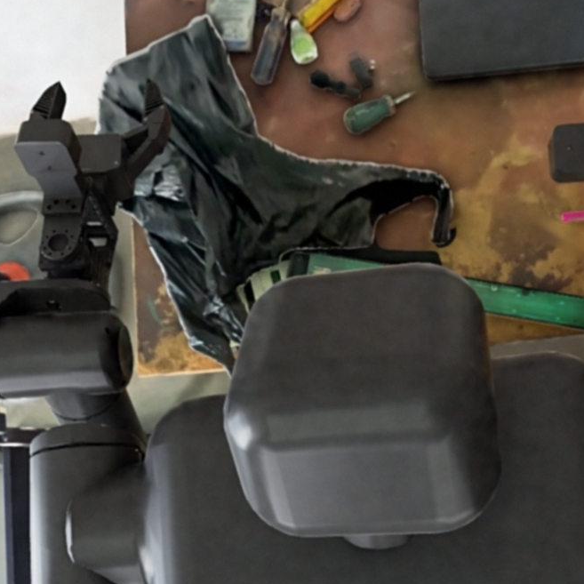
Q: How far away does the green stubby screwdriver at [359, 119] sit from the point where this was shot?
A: 110.5 centimetres
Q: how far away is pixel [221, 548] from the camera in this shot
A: 59.4 centimetres
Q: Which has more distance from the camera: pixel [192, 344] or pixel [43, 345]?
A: Pixel [192, 344]
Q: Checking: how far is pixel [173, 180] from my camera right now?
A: 105.4 centimetres
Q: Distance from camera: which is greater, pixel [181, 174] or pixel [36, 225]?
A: Pixel [36, 225]
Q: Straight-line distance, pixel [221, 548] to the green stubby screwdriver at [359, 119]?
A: 65.2 centimetres
